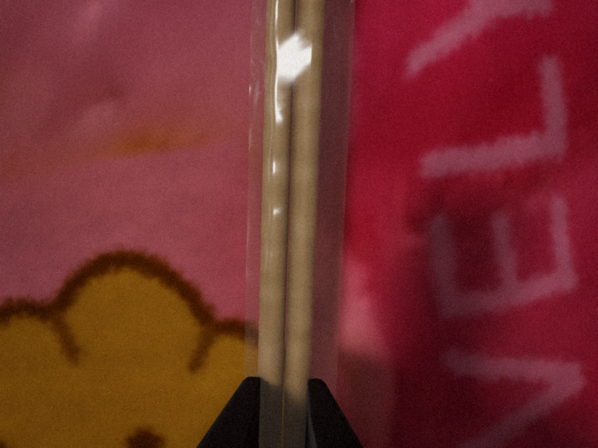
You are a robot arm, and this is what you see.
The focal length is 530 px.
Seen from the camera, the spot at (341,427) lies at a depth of 8 centimeters.
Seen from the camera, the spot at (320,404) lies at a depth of 9 centimeters.
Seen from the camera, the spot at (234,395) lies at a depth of 9 centimeters.
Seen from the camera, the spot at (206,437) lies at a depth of 8 centimeters.
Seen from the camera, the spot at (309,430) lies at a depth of 9 centimeters.
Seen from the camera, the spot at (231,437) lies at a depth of 8 centimeters.
